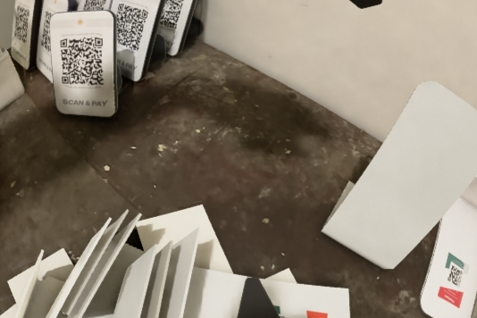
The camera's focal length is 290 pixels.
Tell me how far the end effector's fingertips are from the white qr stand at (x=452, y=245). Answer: 37.8 centimeters
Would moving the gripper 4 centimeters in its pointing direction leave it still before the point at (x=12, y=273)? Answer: yes
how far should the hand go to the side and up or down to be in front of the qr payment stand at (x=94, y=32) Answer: left by 18.3 centimeters, up by 8.0 centimeters
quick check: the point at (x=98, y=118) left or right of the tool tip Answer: left
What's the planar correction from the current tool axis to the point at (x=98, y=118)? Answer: left by 19.7 centimeters, down by 4.5 centimeters
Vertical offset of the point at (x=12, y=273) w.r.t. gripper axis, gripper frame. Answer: down by 14.6 centimeters
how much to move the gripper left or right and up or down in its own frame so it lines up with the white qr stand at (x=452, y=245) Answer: right by 30.8 centimeters, down by 16.6 centimeters
